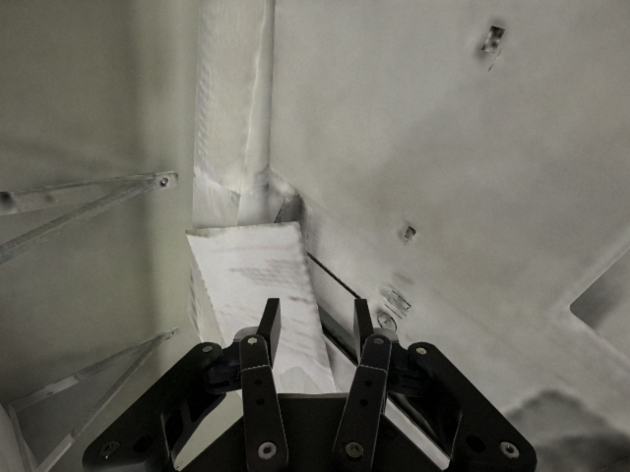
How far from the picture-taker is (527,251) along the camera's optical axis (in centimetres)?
15.8

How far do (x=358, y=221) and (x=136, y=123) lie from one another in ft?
1.220

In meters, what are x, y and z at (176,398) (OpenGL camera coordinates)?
(-0.052, -0.061, -0.120)

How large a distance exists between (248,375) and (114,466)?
4.5 cm

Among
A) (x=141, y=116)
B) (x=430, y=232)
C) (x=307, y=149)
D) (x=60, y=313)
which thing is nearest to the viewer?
(x=430, y=232)

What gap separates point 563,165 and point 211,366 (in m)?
0.174

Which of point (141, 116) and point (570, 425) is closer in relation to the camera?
point (570, 425)

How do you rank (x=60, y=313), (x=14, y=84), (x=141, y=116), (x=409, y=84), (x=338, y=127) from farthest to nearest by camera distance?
(x=60, y=313), (x=141, y=116), (x=14, y=84), (x=338, y=127), (x=409, y=84)

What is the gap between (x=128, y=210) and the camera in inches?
19.83

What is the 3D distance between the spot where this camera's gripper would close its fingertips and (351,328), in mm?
119

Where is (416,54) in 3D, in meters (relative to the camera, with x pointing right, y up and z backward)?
(0.052, 0.093, -0.160)

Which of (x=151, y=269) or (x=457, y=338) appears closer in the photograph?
(x=457, y=338)

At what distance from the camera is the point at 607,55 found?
0.112 meters

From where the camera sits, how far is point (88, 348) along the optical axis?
601 mm

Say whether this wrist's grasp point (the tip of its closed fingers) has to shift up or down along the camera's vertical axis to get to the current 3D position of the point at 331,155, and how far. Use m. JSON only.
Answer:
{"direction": "up", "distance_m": 0.105}

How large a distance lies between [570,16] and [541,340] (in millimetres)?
153

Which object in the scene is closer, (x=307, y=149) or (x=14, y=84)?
(x=307, y=149)

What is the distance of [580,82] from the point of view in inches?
4.73

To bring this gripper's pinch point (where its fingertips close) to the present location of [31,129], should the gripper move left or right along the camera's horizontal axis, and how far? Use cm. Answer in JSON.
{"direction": "left", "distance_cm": 32.3}

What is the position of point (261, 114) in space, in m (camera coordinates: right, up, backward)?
(-0.044, 0.099, -0.261)

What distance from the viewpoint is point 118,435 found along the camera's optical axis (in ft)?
0.339

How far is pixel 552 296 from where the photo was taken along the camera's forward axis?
15.7 centimetres

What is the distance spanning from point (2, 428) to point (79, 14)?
1.940ft

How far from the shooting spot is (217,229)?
337mm

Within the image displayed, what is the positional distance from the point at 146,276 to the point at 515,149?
621 mm

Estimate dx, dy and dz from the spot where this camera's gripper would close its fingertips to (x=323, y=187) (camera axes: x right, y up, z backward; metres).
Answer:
(0.005, 0.085, -0.057)

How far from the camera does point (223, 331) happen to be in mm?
397
